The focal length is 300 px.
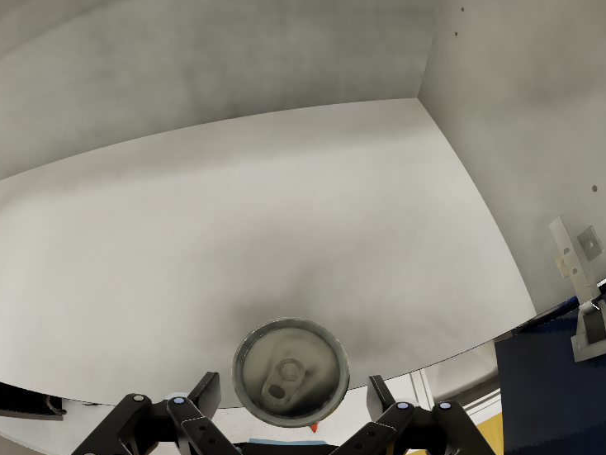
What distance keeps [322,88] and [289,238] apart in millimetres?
205

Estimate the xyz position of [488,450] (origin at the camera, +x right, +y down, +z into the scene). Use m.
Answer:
(0.062, 0.079, 0.068)

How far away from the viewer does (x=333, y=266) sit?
0.859 ft

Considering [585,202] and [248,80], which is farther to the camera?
[248,80]

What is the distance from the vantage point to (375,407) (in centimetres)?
13.2

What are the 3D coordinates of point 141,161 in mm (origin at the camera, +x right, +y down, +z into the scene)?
(-207, -80, 333)

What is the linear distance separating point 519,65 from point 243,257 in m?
0.31

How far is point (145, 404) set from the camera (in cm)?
10.3

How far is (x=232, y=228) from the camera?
11.15 inches

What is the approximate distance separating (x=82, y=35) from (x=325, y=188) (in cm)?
32.6

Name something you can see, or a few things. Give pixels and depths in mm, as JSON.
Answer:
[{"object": "can", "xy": [286, 356], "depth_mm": 130}]

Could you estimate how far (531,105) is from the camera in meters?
0.19

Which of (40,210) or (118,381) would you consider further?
(40,210)

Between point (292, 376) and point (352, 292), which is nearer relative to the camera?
point (292, 376)

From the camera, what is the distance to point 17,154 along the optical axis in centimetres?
30.7

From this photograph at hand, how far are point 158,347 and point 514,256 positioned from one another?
35.1 cm

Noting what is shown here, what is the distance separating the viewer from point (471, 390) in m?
0.81

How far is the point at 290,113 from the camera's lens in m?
0.37
